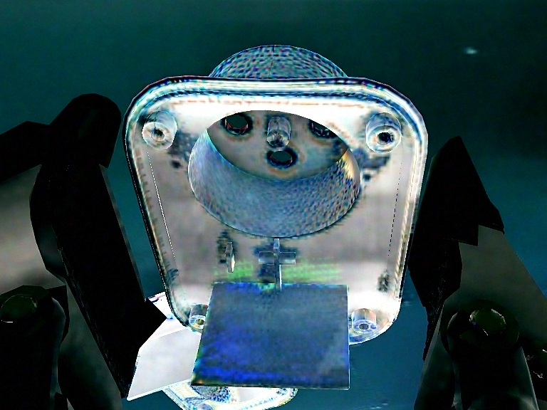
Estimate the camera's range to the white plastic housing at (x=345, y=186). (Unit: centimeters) I'd say 12.3 centimetres.
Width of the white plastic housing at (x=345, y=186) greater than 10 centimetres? no
